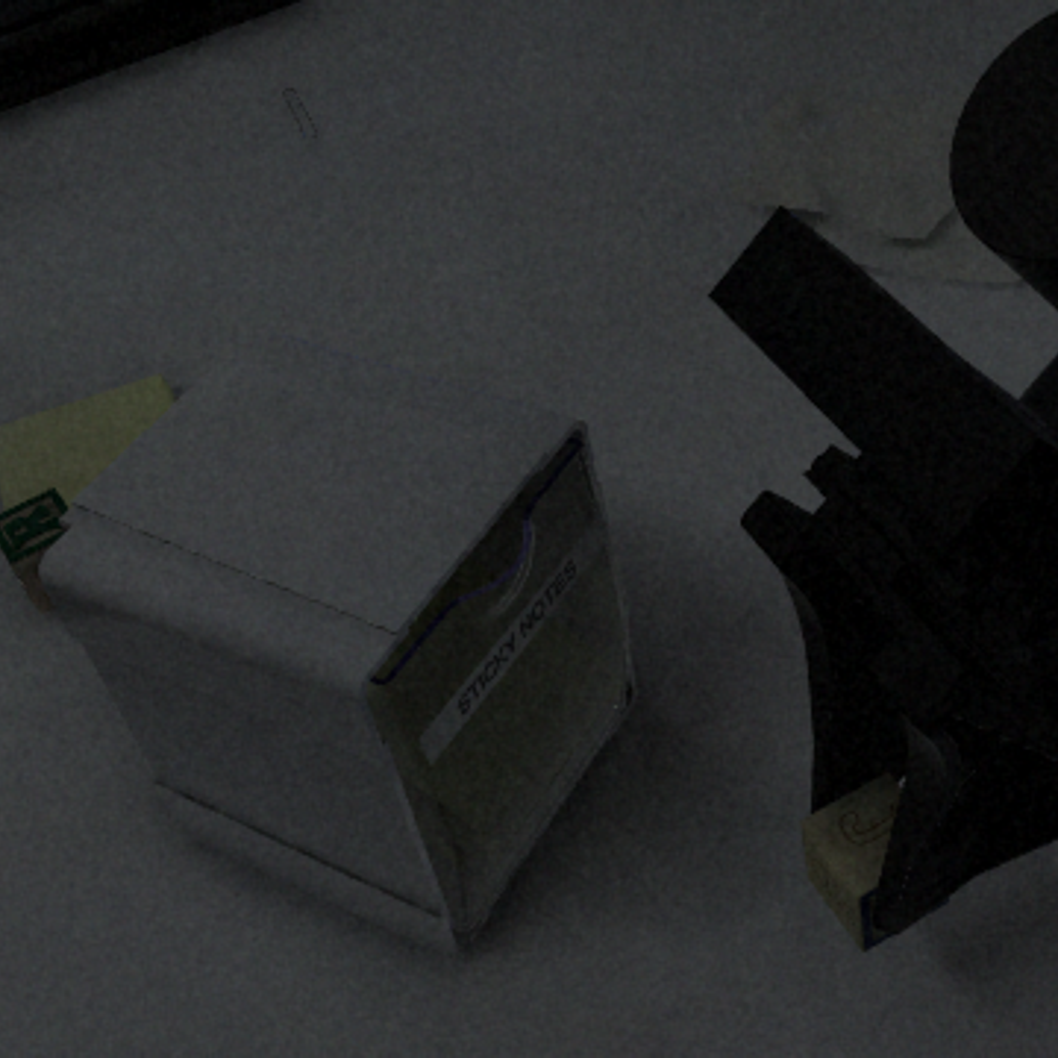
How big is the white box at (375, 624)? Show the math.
Actual size ≈ 18.7 cm
Endpoints: (82, 489), (613, 733)
Apparent size = sqrt((613 - 82)^2 + (733 - 489)^2) = 584 px
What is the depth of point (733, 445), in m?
0.693
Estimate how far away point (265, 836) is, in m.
0.540
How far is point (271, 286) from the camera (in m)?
0.803
